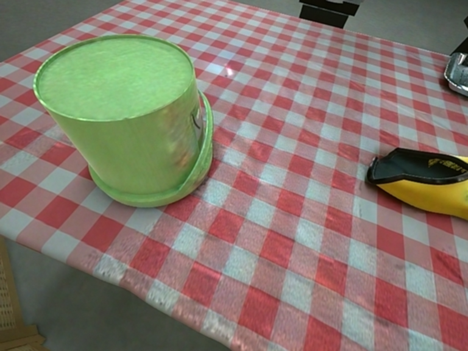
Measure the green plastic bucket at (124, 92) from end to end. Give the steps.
Actual span: about 12.4 cm
Opposite edges: (81, 153), (193, 64)
Apparent span = sqrt((193 - 81)^2 + (153 - 64)^2) = 143 px
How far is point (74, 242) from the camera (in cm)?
20.1
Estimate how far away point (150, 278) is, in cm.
18.9
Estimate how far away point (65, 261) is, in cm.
19.4
